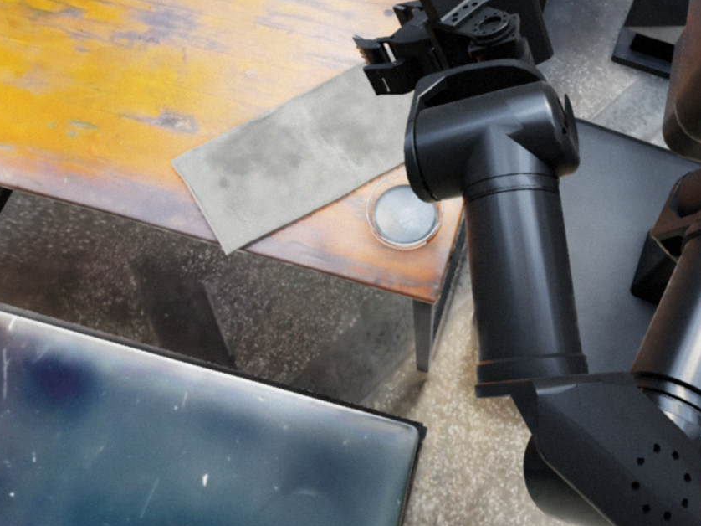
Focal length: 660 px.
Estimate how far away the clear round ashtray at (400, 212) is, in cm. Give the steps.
Actual span ≈ 11.2 cm
Edge pixels: (371, 191), (434, 237)
Span in the image = √((434 - 371)² + (237 - 191)²) = 78 px
Distance from the camera = focal length · actual span / span in the image = 660 · 11.2 / 78 = 94.8 cm
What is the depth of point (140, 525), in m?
1.014
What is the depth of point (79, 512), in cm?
102.0
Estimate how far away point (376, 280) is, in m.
0.913
